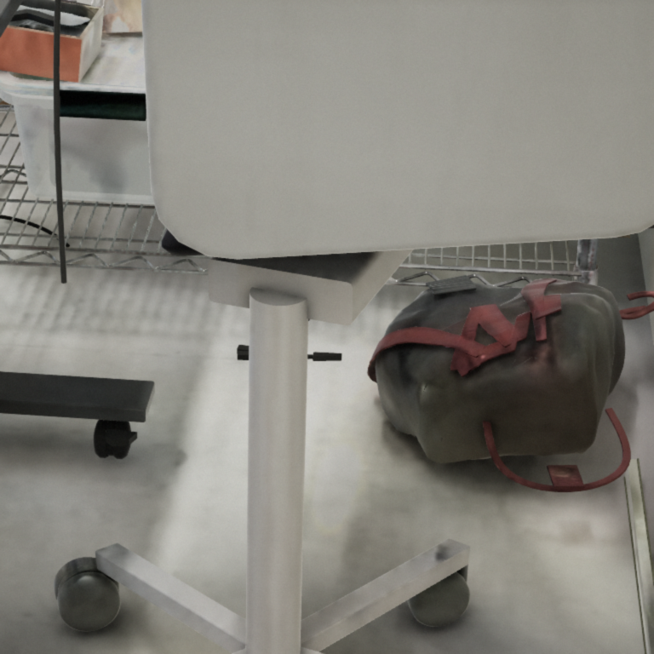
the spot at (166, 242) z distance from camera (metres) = 1.79
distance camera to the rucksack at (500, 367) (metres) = 2.43
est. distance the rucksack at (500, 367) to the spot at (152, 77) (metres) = 0.87
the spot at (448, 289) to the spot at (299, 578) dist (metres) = 0.77
